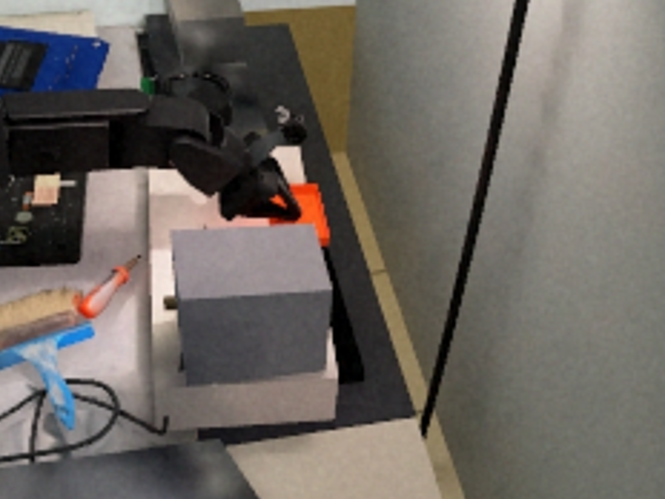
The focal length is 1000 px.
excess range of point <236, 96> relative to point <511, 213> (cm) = 34.7
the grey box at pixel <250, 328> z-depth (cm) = 101.2
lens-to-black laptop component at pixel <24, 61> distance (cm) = 150.3
